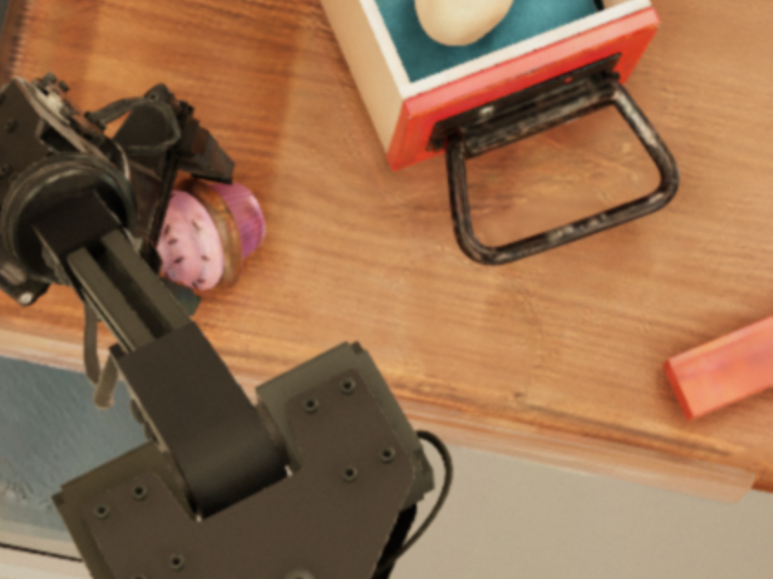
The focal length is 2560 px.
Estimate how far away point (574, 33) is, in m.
1.069
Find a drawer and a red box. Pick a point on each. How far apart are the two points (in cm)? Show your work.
Drawer: at (437, 117), depth ≈ 107.9 cm
Red box: at (722, 371), depth ≈ 111.7 cm
Gap across the image ≈ 16.7 cm
Depth gap = 111.7 - 107.9 = 3.8 cm
Straight-line distance = √(gap across the image² + depth gap²) = √(16.7² + 3.8²) = 17.1 cm
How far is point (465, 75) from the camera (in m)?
1.066
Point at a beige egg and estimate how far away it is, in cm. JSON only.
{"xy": [474, 4], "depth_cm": 108.3}
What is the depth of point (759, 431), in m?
1.128
